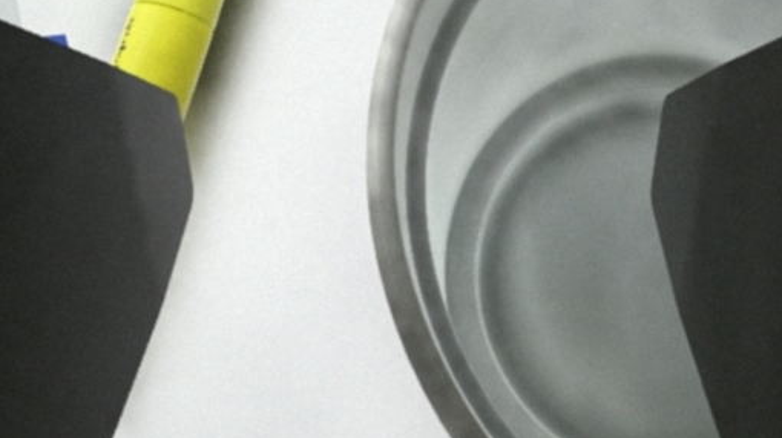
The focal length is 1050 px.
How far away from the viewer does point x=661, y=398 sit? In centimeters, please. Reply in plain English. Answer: Its depth is about 18.1 centimetres.
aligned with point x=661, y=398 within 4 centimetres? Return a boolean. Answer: false
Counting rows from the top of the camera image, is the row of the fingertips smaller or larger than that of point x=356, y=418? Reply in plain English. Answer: The row number is smaller for the fingertips.
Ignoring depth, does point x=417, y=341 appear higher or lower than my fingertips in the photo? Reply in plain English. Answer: In the photo, point x=417, y=341 appears lower than the fingertips.
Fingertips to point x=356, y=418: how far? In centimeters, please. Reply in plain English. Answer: Around 12.0 centimetres to point x=356, y=418.
